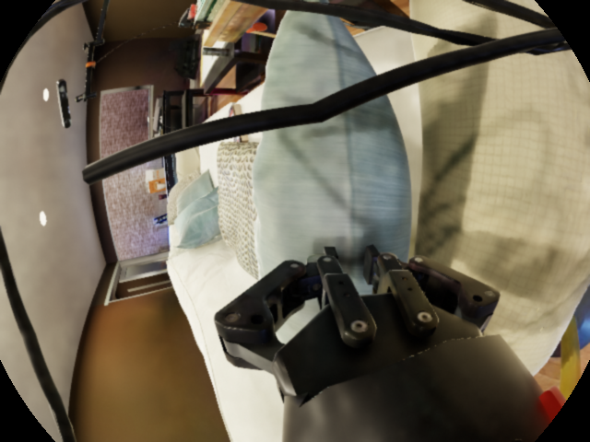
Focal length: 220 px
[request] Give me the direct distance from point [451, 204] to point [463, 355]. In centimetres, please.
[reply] Approximately 16.4 centimetres.
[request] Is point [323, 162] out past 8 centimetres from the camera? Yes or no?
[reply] Yes
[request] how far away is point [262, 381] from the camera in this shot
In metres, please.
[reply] Roughly 0.395 metres from the viewpoint.
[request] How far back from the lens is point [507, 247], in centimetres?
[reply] Roughly 10.4 centimetres from the viewpoint.
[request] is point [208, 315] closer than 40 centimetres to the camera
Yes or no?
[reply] No
